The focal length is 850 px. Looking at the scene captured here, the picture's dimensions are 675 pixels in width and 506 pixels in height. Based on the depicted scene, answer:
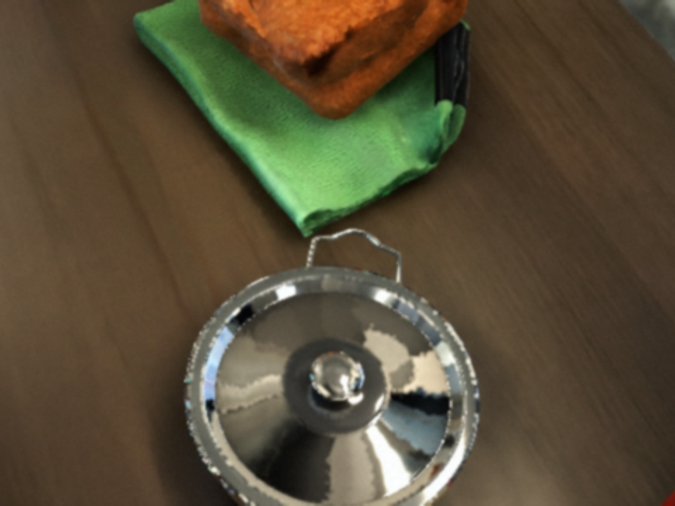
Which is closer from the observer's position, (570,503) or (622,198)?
(570,503)

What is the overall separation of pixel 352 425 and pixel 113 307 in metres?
0.113

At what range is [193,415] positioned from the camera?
27.2cm

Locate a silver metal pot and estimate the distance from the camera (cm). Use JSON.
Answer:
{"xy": [308, 259], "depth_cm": 32.2}

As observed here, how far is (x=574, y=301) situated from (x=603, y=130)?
10.8cm

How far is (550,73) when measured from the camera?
1.439ft

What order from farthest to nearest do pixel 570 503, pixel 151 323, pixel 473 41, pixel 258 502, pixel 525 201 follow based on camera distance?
1. pixel 473 41
2. pixel 525 201
3. pixel 151 323
4. pixel 570 503
5. pixel 258 502

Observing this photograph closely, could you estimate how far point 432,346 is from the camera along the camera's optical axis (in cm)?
30.0

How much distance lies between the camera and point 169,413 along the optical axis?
12.03 inches

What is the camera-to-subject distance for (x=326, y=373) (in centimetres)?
27.5

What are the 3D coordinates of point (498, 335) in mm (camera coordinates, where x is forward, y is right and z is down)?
(340, 65, 33)

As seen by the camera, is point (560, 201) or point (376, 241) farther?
point (560, 201)

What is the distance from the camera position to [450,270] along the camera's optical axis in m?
0.357

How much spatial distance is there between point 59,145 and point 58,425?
0.135m

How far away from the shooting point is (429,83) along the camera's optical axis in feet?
1.286

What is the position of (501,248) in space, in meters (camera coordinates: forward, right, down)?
(0.367, 0.071, -0.002)

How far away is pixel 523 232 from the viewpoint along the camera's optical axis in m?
0.373

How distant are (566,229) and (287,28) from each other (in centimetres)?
15.1
